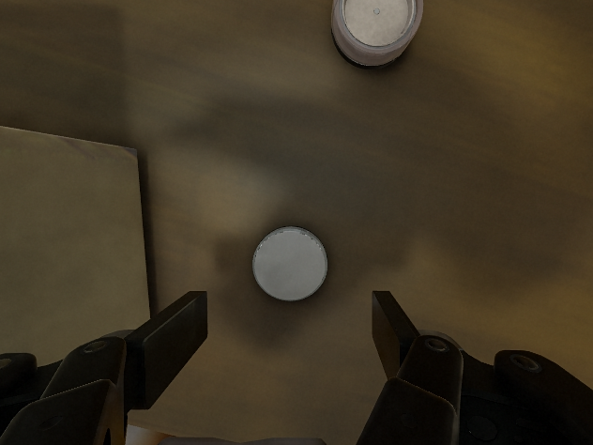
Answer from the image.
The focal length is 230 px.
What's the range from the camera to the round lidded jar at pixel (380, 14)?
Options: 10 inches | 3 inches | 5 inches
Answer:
5 inches
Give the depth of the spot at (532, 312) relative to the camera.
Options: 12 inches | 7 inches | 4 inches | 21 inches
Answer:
7 inches
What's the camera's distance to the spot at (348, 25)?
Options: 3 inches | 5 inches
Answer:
5 inches
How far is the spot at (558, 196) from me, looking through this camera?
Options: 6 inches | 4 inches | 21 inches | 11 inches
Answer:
6 inches
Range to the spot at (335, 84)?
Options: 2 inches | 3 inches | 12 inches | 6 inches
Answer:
6 inches
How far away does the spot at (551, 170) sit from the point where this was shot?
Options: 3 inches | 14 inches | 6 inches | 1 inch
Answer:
6 inches
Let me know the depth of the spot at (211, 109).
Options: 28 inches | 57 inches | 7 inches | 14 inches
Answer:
7 inches
